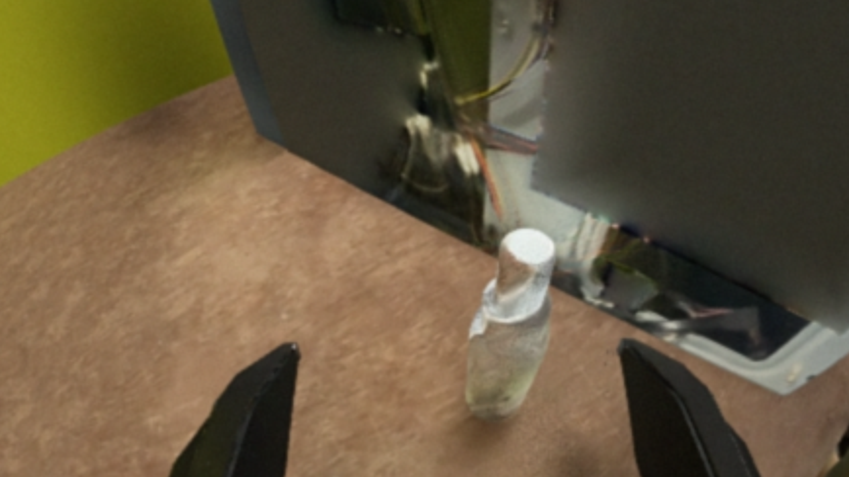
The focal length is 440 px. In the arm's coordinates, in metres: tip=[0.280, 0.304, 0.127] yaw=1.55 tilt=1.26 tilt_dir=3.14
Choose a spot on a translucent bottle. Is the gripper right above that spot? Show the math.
Translucent bottle: at (517, 343)
Going straight down, the gripper lands at: (460, 438)
Offset right in the image ≈ 0.018 m
Offset up in the image ≈ 0.010 m
Image right, in the arm's axes = (cos(yaw), sin(yaw)) = (cos(1.55), sin(1.55)) = (0.021, 1.000)
Image up, in the arm's axes = (-sin(yaw), cos(yaw)) = (-1.000, 0.021)
Move = offset right × image right + offset up × image up = 0.018 × (0.021, 1.000) + 0.010 × (-1.000, 0.021) = (-0.010, 0.018) m
Target = tip + move = (0.280, 0.304) + (-0.010, 0.018) = (0.270, 0.322) m
Distance to move = √((-0.010)² + 0.018²) = 0.021 m
Lined up (within 0.02 m)? 0.021 ≥ 0.02, so no
